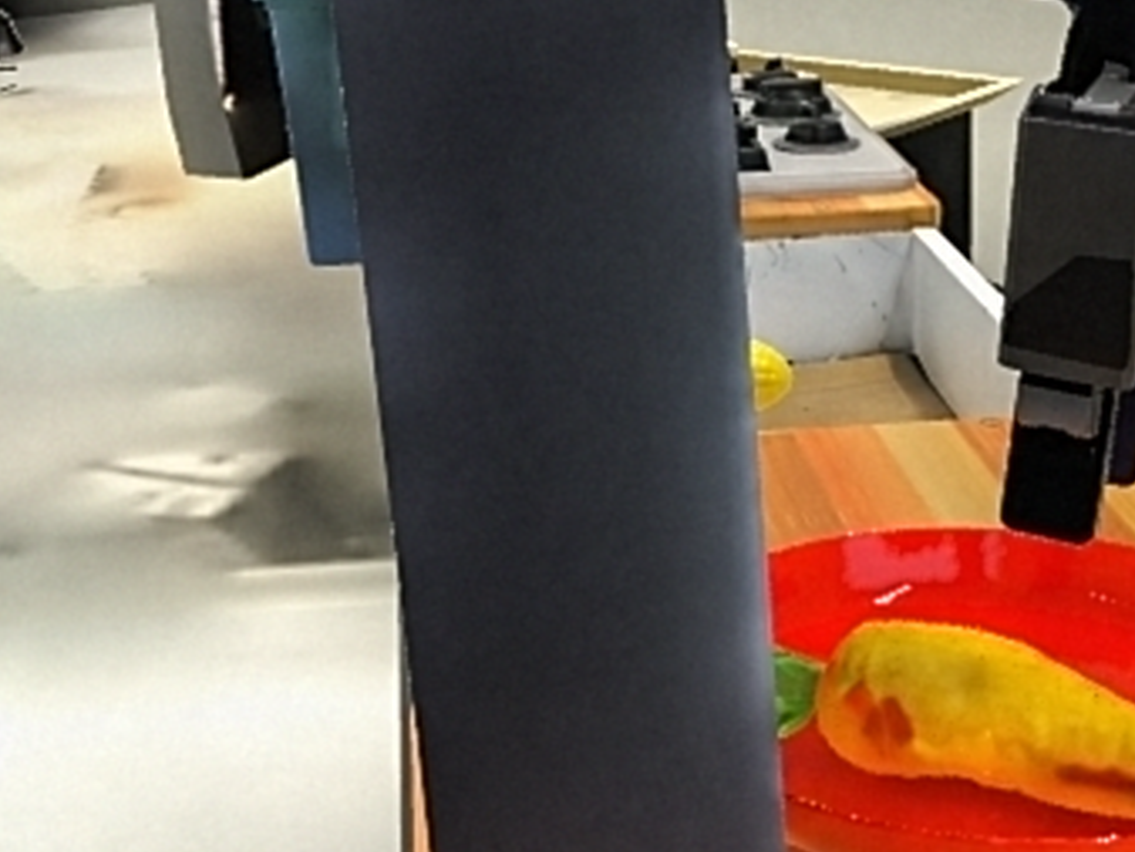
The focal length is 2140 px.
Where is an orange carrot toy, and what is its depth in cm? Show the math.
Location: (1079, 752)
Endpoints: (1014, 787), (1040, 652)
Size in the image = sqrt((1040 - 1014)^2 + (787 - 652)^2) = 137 px
Physical size ≈ 3.4 cm
Distance = focal length * physical size / size in the image = 2140 * 3.4 / 137 = 53.1 cm
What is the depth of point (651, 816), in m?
0.461
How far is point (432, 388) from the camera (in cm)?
43.7
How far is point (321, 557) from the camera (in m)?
2.108
